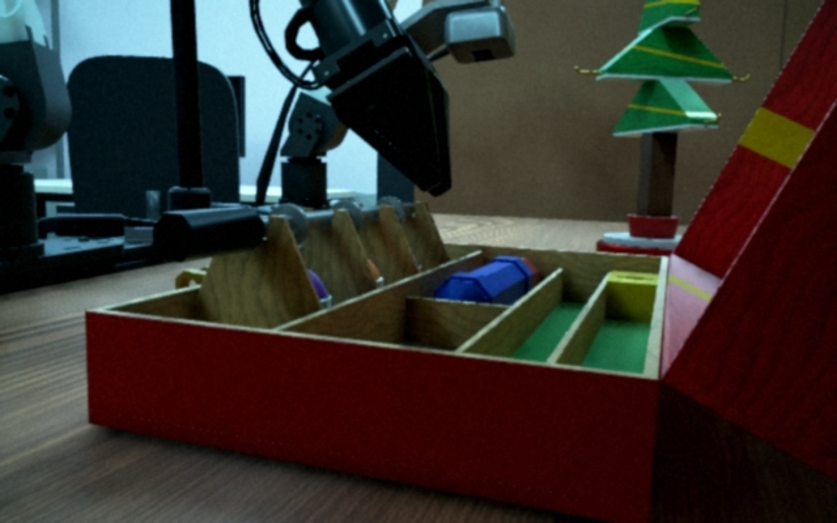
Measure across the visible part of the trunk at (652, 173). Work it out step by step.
Actual size ~ 3.4 cm
Opposite edges: (639, 173), (674, 175)
Size in the image = sqrt((674 - 639)**2 + (175 - 173)**2) = 35 px
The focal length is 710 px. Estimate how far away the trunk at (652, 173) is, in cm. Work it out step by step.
Distance from the camera = focal length * actual size / size in the image = 710 * 3.4 / 35 = 69.0 cm
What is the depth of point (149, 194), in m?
1.953
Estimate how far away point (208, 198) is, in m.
0.726
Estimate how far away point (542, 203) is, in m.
1.447
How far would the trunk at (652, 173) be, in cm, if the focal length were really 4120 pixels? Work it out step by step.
Distance from the camera = focal length * actual size / size in the image = 4120 * 3.4 / 35 = 400.2 cm
